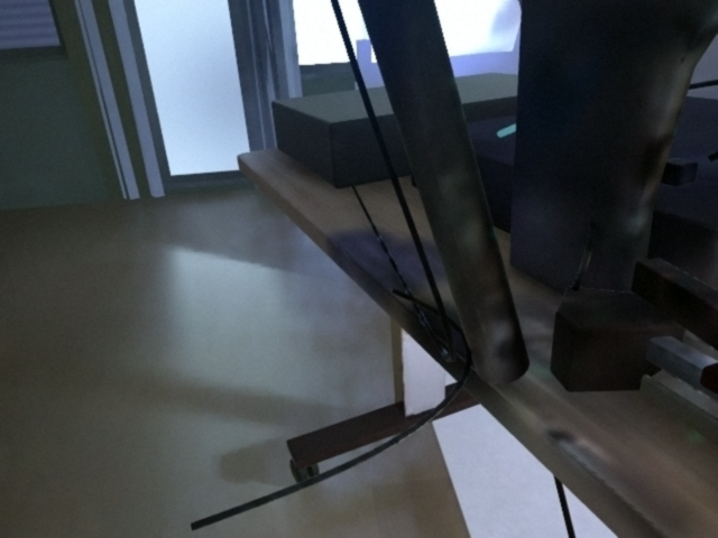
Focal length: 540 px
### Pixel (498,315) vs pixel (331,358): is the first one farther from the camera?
Nope

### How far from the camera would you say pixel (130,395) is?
1515 millimeters

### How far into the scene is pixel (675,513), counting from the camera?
237 millimeters

